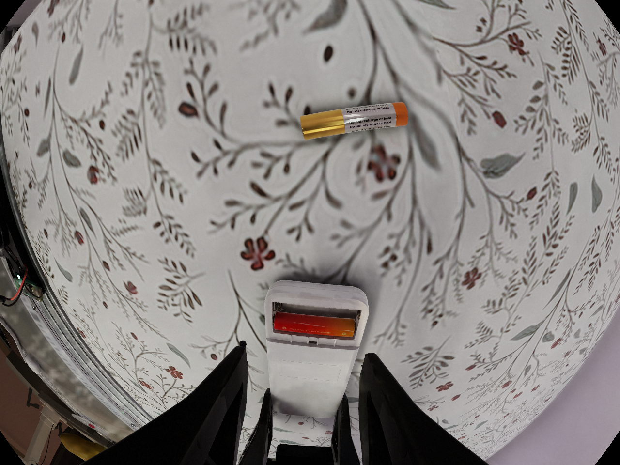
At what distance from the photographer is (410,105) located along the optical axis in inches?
3.77

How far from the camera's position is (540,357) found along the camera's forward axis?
174 mm

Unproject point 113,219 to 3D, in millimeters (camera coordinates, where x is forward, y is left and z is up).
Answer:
(124, 122, 8)

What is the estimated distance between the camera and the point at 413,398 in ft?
0.617

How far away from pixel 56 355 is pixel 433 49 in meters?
0.547

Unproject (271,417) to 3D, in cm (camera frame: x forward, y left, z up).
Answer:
(16.6, 3.2, -15.0)

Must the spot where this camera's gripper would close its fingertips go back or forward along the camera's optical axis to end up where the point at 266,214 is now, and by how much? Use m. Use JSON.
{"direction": "forward", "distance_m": 0.031}

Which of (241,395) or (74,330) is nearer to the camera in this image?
(241,395)

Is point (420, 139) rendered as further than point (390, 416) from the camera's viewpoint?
Yes

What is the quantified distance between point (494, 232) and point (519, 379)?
23.4 cm

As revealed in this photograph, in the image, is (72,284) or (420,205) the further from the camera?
(72,284)

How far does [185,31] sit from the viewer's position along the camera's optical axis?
83 millimetres

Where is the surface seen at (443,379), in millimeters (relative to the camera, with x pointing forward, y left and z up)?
(175, -118, -129)

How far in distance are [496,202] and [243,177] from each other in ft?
0.434

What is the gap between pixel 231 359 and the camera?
0.249ft

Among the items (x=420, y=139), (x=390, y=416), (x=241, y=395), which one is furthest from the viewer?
(x=420, y=139)

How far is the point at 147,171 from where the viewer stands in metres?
0.112

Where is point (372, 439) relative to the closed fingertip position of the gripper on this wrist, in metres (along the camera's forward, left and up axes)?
(-0.023, -0.023, -0.021)

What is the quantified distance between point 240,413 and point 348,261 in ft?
0.287

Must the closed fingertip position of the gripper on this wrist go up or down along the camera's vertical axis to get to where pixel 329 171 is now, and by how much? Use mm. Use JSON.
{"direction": "up", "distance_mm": 78}

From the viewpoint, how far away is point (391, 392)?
0.200ft

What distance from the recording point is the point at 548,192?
0.105m

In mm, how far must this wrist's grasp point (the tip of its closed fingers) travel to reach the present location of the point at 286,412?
127

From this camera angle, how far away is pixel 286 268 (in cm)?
13.1

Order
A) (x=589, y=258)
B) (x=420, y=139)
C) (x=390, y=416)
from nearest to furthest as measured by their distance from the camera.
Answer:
1. (x=390, y=416)
2. (x=420, y=139)
3. (x=589, y=258)

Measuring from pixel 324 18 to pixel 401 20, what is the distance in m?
0.034

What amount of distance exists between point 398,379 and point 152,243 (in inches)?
8.00
